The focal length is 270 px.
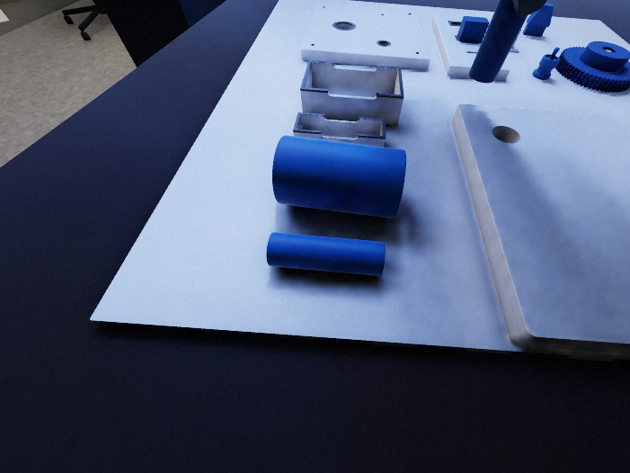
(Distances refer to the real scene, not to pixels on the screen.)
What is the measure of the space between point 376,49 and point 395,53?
0.017m

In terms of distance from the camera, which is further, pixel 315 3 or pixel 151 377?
pixel 315 3

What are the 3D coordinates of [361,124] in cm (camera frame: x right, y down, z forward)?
(3.3, -7.1, 16.4)

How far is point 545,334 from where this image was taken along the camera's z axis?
8.7cm

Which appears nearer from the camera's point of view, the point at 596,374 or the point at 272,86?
the point at 596,374

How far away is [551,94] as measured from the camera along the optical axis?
0.620ft

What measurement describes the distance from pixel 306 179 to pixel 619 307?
134 mm

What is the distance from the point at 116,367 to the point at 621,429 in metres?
0.189

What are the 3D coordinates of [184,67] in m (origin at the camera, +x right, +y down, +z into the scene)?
(-0.104, -0.144, 0.242)

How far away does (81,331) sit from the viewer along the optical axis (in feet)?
0.409

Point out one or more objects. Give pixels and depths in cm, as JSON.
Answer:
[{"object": "blue peg", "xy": [493, 61], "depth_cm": 13.3}, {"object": "narrow blue cylinder", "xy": [312, 257], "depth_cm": 11.2}, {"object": "large blue cylinder", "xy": [293, 178], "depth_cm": 11.9}]

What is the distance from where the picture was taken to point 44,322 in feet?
0.420

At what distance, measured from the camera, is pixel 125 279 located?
129mm

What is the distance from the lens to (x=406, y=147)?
0.539 ft

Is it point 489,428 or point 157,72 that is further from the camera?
point 157,72

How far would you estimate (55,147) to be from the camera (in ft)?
0.625

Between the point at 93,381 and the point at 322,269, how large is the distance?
0.093 m

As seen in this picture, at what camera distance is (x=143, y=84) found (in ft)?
0.751
